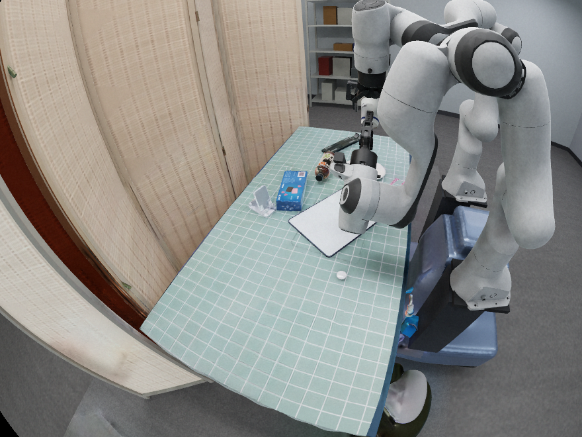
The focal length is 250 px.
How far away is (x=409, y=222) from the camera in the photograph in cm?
54.0

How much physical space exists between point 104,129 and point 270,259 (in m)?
0.764

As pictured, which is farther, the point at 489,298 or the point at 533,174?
the point at 489,298

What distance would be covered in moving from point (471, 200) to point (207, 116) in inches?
46.25

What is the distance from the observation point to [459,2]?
0.376 m

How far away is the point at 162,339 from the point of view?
59.6 centimetres

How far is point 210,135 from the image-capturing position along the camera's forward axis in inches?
41.01

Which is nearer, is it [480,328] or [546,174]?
[546,174]

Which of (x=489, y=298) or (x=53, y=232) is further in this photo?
(x=489, y=298)

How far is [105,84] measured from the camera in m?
0.633

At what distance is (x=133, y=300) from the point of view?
24.97 inches

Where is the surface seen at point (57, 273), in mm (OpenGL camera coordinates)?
(-550, -137, -406)

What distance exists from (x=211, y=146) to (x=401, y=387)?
136.7 cm

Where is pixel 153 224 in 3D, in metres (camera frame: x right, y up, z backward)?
(-0.635, -0.034, -1.048)

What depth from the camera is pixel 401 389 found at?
0.855 meters

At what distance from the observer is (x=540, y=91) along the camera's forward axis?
0.223m

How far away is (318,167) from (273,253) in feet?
1.422
